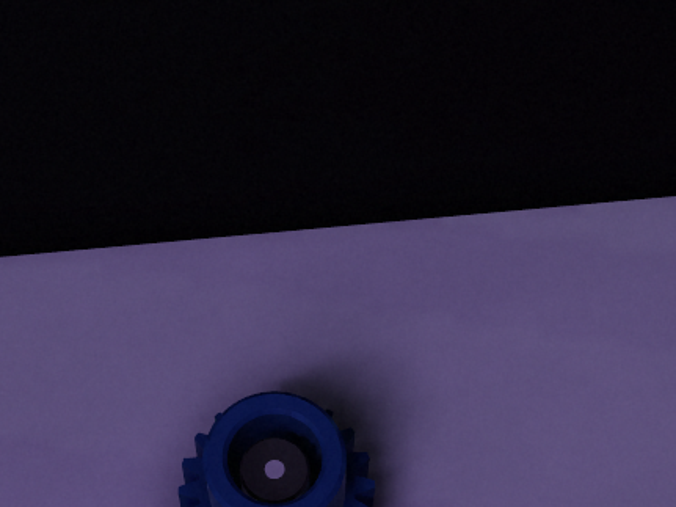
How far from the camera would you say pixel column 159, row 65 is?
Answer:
25.5 cm.
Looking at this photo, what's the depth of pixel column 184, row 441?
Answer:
22.4 cm.
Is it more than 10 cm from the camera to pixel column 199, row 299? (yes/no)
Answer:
Yes.
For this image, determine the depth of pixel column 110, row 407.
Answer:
22.6 cm.
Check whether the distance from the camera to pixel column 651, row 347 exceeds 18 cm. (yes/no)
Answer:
Yes.
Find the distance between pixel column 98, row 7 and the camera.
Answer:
25.9 cm.
